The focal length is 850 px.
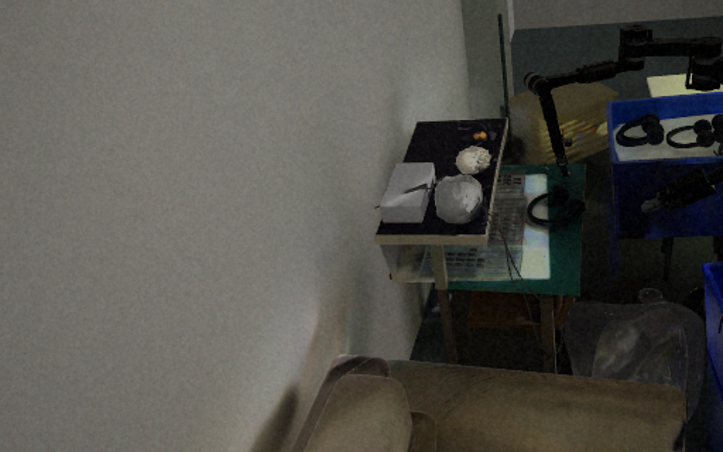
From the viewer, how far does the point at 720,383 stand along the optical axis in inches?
105.44

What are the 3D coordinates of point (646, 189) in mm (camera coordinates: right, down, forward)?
(1083, -137, 3235)

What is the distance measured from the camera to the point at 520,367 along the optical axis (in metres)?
2.871

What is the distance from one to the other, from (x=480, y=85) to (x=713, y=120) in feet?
4.585

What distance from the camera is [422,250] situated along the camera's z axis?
2.882m

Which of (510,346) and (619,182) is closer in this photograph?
(510,346)

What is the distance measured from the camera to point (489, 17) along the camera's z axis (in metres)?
4.287

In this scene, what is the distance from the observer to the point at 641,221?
3.318 m

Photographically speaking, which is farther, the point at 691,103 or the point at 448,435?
the point at 691,103

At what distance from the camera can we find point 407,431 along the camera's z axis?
2236mm

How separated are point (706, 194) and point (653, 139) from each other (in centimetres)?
77.6

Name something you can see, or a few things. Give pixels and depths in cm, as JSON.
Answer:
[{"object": "black headphones", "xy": [555, 194], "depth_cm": 294.6}, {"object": "white box", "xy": [411, 195], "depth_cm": 267.2}, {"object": "white sheet", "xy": [537, 263], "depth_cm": 272.5}]

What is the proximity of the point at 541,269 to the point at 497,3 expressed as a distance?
2.035 m

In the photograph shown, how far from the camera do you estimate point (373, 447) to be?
6.762 ft

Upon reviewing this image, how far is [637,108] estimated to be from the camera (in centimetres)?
357.1

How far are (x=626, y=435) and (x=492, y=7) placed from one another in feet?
8.301

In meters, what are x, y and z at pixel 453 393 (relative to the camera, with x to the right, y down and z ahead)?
(0.279, 0.505, 2.568)

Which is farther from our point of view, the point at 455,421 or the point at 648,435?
the point at 455,421
